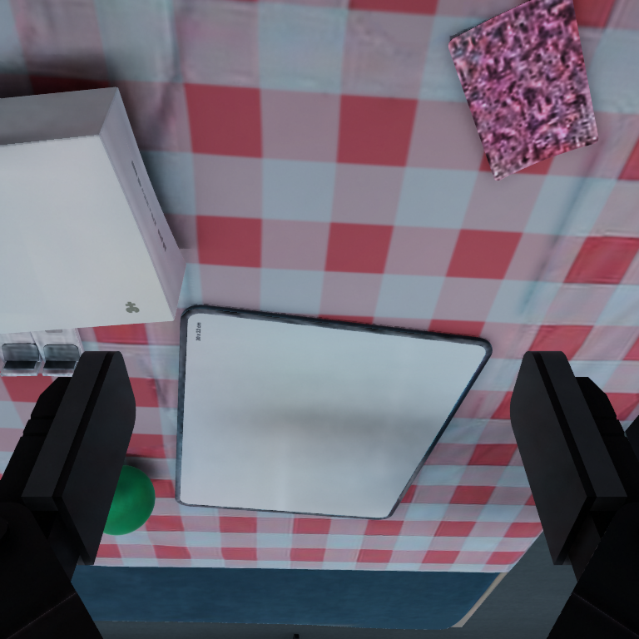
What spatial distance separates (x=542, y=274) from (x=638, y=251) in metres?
0.06

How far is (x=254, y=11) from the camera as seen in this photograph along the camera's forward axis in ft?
0.94

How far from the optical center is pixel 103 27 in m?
0.29

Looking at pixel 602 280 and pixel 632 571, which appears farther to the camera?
pixel 602 280

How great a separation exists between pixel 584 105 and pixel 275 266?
20.0 cm

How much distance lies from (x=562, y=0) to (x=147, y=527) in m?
0.64

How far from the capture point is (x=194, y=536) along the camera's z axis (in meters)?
0.71

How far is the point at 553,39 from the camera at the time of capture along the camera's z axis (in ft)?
0.96

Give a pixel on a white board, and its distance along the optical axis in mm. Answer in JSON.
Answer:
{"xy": [257, 427], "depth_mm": 536}

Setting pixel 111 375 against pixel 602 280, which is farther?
pixel 602 280

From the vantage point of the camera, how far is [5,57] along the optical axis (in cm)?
30.0

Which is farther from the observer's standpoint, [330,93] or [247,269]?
[247,269]

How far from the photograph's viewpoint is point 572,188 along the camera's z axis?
35.9 cm

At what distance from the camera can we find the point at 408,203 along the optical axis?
0.37m

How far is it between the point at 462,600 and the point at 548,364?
2.844 ft

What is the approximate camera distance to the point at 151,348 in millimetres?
462

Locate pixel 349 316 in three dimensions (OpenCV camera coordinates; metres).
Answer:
(0.021, -0.002, 0.439)

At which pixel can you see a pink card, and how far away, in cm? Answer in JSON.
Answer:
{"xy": [503, 60], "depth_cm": 30.2}

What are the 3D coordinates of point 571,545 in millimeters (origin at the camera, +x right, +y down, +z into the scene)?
(45, 40, 110)
